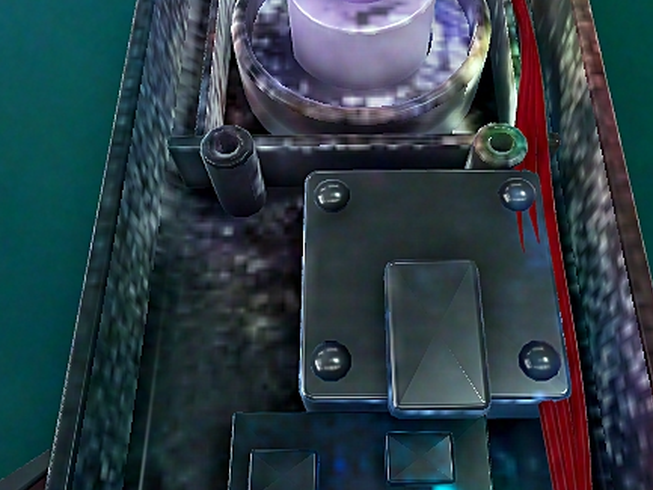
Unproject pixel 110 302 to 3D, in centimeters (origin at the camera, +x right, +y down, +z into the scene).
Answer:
(-2.8, 0.8, 7.7)

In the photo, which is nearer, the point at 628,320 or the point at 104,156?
the point at 628,320

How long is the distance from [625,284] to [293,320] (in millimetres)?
47

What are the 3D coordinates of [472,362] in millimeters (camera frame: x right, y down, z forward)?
(17, 14, 69)

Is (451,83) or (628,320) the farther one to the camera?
(451,83)

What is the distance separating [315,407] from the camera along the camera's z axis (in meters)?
0.074

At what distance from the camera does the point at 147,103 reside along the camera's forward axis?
93mm

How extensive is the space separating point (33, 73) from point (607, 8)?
151 millimetres

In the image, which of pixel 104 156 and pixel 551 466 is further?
pixel 104 156

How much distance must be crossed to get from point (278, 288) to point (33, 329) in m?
0.065

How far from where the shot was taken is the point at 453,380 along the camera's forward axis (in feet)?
0.223

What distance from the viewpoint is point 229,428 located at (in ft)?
0.273

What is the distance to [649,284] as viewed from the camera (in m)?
0.073

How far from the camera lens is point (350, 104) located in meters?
0.098

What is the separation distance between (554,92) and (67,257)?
0.347 ft

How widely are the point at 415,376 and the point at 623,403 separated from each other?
2.9cm

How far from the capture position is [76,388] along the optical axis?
7.0 centimetres

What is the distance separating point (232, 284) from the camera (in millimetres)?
93

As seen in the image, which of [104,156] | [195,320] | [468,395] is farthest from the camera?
[104,156]

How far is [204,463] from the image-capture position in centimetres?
8.1

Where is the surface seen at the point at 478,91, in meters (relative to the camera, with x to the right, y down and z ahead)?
(0.028, -0.028, 0.109)

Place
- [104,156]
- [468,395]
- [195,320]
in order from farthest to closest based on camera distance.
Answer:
[104,156] → [195,320] → [468,395]
